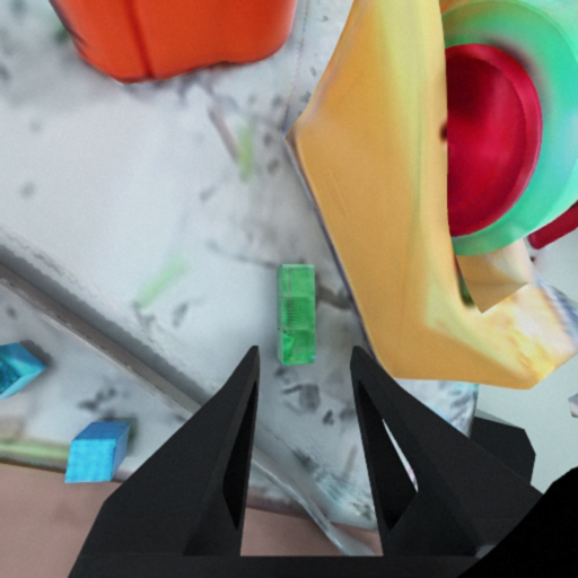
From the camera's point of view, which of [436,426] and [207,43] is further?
[207,43]

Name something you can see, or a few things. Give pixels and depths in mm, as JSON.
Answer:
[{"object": "blue cube", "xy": [95, 461], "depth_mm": 129}, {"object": "green block", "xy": [290, 309], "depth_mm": 155}]

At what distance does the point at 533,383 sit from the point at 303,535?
16.5 centimetres

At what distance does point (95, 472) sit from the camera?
128 mm

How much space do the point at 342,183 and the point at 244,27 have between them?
10.8cm

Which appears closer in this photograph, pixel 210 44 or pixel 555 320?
pixel 555 320

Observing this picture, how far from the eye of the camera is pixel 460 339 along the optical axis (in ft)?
0.392

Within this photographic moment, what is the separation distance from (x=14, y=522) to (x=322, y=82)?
0.904 feet

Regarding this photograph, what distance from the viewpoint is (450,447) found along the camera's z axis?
0.063m

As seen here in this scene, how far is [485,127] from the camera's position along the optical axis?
0.322 feet

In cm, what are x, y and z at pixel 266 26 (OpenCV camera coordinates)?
(-1.3, -15.7, 15.6)

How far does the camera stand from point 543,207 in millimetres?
89

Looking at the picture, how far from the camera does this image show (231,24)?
0.149m

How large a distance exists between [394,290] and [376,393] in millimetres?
71

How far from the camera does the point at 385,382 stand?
90 mm

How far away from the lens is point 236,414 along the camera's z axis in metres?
0.077

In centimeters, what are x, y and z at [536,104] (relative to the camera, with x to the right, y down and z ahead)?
(7.6, -5.6, 8.0)

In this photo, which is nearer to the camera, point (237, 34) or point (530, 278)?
point (530, 278)
